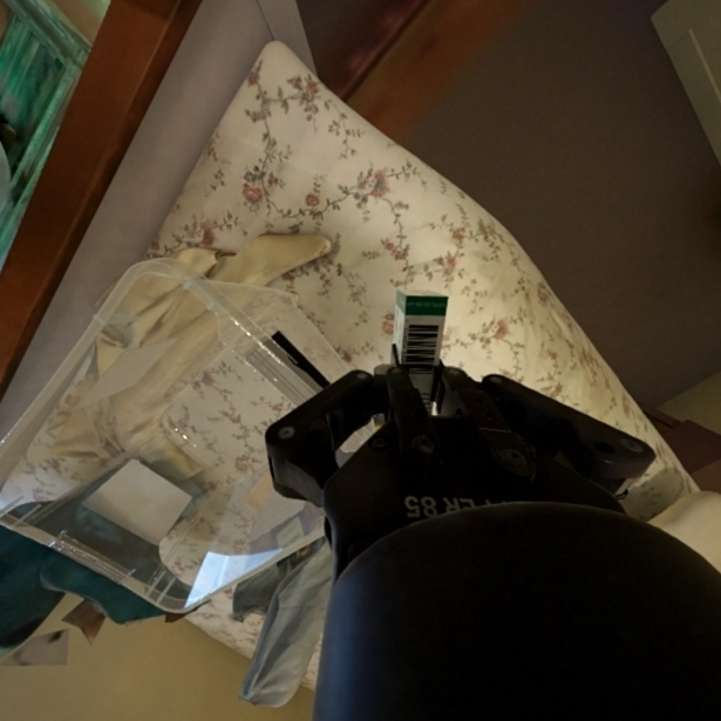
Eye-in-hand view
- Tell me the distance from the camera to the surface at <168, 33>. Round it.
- 11 inches.
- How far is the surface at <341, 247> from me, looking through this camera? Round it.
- 18 inches.
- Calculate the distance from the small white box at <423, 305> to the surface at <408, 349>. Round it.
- 1 inch.
